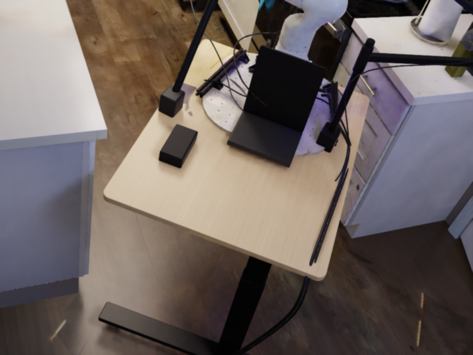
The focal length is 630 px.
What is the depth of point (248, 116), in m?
2.096
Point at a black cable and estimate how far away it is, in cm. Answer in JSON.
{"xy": [344, 179], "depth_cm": 202.2}
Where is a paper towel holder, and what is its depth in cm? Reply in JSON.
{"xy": [425, 39], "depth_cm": 250.5}
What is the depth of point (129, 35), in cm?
366.0
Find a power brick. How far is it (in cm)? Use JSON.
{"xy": [178, 149], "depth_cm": 191.0}
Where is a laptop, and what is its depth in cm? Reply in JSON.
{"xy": [276, 143], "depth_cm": 203.2}
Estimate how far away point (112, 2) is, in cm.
385.2
